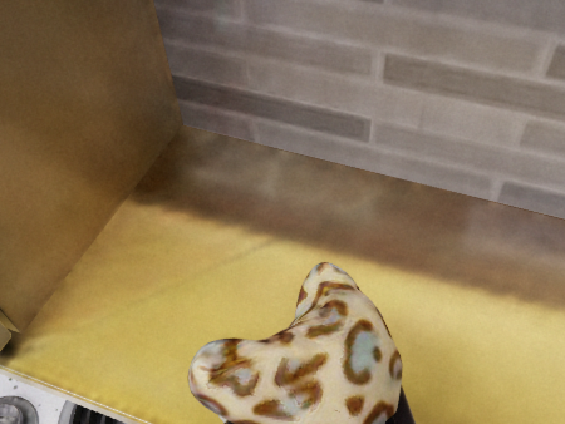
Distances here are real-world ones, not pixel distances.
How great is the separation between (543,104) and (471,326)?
0.08 metres

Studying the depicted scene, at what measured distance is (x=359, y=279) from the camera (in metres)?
0.21

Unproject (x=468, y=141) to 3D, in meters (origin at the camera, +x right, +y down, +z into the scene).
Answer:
(0.075, -0.028, 0.217)

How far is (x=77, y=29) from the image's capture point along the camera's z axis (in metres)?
0.19

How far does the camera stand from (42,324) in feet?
0.68

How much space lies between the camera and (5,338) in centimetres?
19.5

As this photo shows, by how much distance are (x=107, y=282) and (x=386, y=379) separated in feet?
0.45

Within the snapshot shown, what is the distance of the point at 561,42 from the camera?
17.3 centimetres

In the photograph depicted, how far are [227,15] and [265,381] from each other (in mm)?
156

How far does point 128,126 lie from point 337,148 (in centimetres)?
9.0

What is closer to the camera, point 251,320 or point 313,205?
point 251,320

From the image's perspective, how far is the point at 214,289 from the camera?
0.21 m

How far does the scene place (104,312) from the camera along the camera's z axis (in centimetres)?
20.9

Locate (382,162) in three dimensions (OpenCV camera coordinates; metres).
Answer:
(0.045, -0.022, 0.244)

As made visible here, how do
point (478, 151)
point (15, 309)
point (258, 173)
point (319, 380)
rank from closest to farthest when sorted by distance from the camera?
point (319, 380)
point (15, 309)
point (478, 151)
point (258, 173)

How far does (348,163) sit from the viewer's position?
253 millimetres

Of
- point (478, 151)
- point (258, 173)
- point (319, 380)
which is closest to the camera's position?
point (319, 380)

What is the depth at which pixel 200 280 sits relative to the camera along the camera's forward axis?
0.710 feet

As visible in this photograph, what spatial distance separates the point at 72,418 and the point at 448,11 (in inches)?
15.41

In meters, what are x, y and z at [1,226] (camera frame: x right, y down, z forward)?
(-0.090, 0.004, 0.181)

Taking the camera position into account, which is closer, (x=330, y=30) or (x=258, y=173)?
(x=330, y=30)

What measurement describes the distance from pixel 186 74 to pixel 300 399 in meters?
0.18

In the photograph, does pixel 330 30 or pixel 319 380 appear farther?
pixel 330 30
